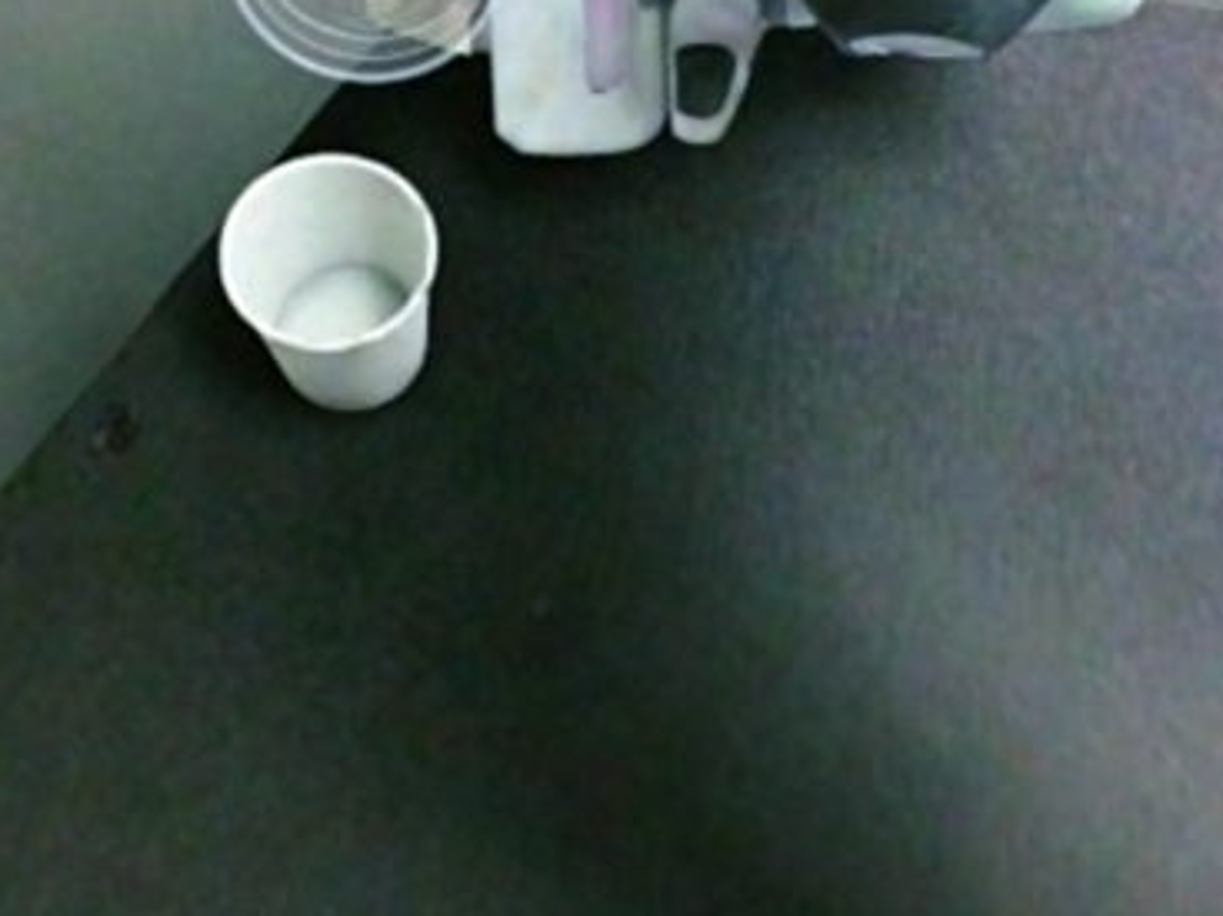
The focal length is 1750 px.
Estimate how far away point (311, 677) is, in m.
0.71
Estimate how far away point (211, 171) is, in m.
1.65
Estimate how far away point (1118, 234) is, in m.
0.79
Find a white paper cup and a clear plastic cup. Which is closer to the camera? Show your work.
White paper cup: pixel (314, 304), depth ≈ 75.8 cm
Clear plastic cup: pixel (324, 38), depth ≈ 66.1 cm
Compare the depths: 66.1 < 75.8
Closer to the camera: clear plastic cup
